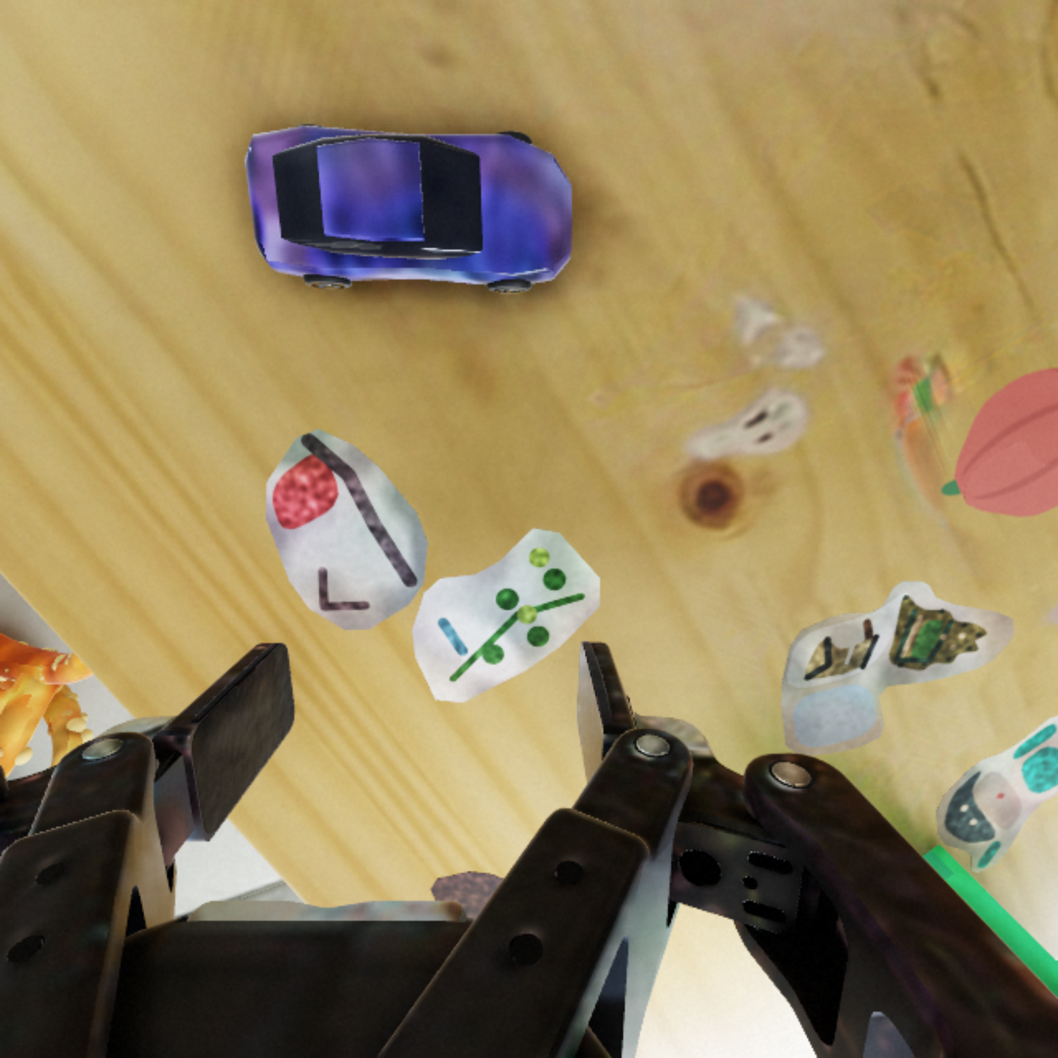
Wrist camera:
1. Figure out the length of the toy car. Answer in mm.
~75 mm
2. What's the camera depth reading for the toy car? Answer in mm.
~119 mm
